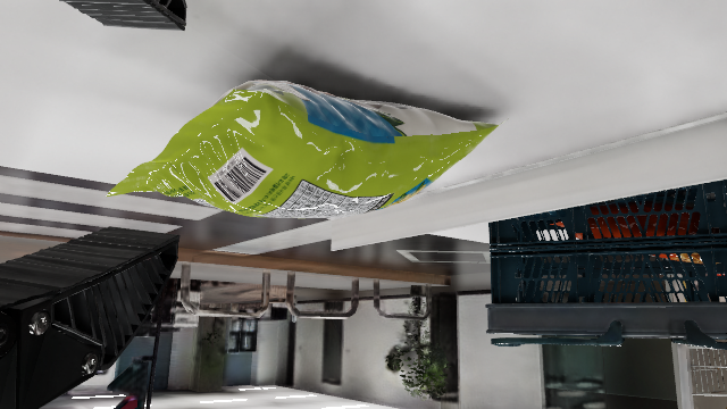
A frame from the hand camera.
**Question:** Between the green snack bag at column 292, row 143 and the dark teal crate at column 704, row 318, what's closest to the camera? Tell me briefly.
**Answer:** The green snack bag, it seems.

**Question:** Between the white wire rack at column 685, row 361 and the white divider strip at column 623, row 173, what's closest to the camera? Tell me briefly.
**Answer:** The white divider strip, it seems.

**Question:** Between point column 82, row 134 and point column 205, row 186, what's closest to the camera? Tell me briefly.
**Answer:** Point column 205, row 186, it seems.

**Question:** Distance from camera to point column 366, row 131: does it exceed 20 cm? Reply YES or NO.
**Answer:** YES

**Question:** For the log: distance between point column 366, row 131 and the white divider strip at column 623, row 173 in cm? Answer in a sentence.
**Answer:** I get 25.1 cm.

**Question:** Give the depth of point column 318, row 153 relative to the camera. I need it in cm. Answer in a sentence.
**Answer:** It's roughly 29.2 cm from the lens.

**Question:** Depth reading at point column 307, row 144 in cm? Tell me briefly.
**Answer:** Looks like 28.4 cm.

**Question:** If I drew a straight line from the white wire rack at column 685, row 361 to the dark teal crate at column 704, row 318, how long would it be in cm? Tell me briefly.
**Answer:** Approximately 83.0 cm.

